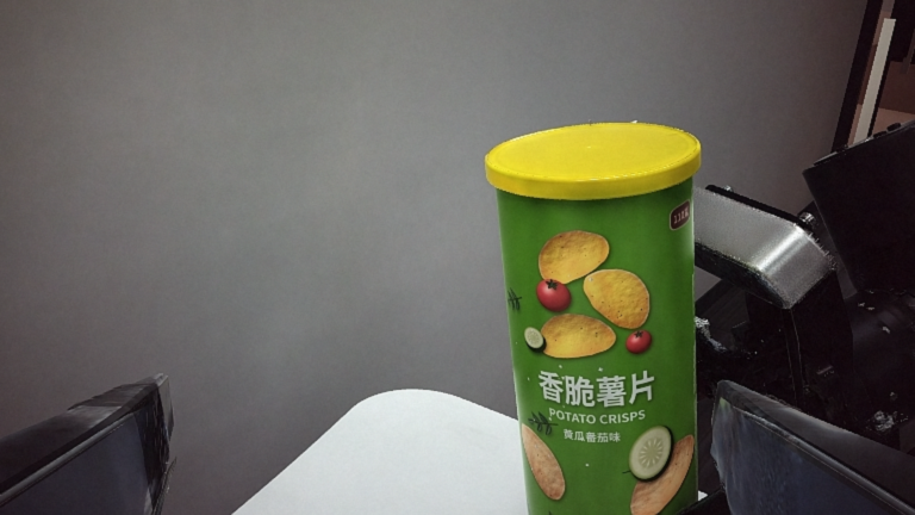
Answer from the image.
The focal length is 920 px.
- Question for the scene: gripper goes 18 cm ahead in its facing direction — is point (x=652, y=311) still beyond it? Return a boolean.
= false
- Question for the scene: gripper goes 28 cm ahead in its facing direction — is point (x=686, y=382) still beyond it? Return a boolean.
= false
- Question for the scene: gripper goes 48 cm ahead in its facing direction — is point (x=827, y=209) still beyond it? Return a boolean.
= false
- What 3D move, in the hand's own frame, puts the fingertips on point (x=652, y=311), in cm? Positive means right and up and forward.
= 6.6, -6.0, 13.4
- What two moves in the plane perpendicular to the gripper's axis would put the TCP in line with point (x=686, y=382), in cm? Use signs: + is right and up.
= 8.3, -9.2
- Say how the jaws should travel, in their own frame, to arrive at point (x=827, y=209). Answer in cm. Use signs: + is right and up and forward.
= 16.5, -7.1, 24.5
